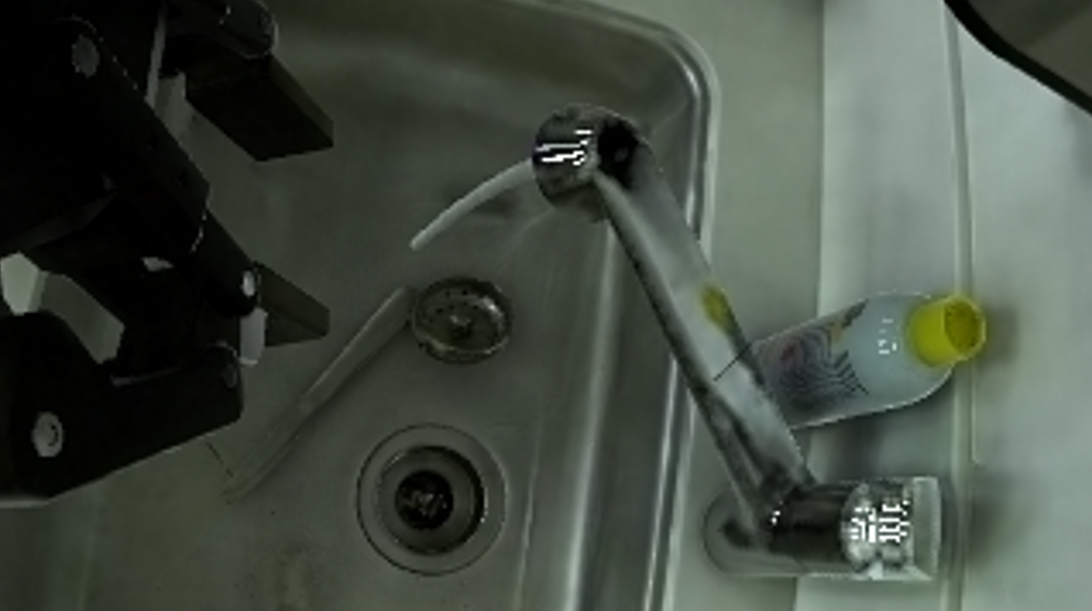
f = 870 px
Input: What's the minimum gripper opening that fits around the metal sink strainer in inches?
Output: About 3.1 inches.
